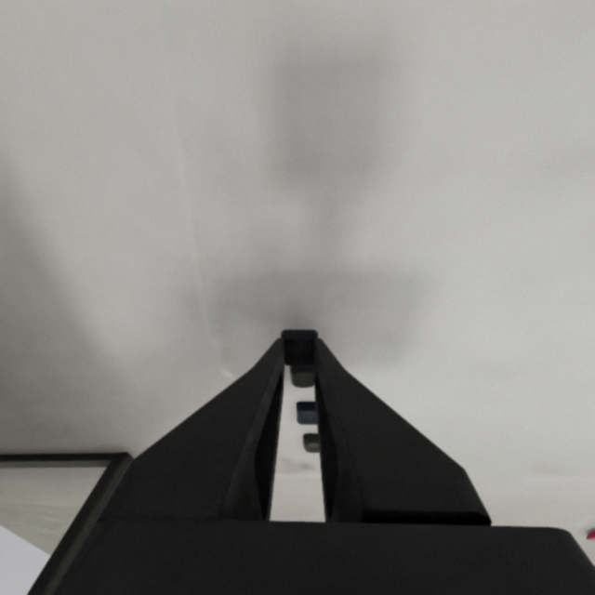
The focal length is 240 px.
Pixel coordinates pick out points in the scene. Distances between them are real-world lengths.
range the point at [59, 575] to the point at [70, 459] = 80 millimetres
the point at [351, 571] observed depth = 31 millimetres
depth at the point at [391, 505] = 35 millimetres
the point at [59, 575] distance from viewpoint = 146 millimetres
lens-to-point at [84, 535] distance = 162 millimetres
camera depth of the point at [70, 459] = 201 millimetres
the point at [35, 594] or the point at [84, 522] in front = The point at [35, 594]
